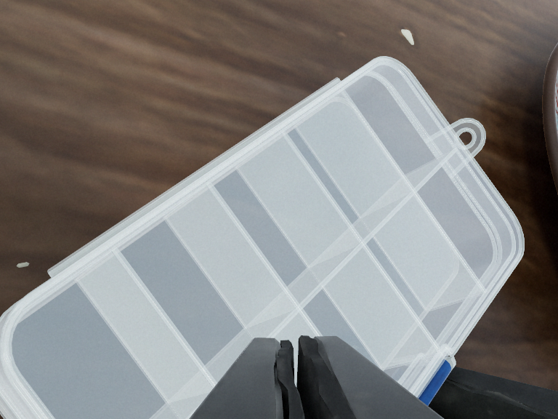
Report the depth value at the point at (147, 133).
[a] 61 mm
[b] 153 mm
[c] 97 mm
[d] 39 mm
[b] 153 mm
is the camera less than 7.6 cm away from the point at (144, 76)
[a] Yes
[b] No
[b] No
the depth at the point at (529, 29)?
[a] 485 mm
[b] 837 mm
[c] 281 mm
[c] 281 mm
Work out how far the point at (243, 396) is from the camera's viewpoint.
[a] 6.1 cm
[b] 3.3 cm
[a] 6.1 cm
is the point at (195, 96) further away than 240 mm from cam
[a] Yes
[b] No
[b] No
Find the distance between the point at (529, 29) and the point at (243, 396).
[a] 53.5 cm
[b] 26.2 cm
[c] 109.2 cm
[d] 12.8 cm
[b] 26.2 cm
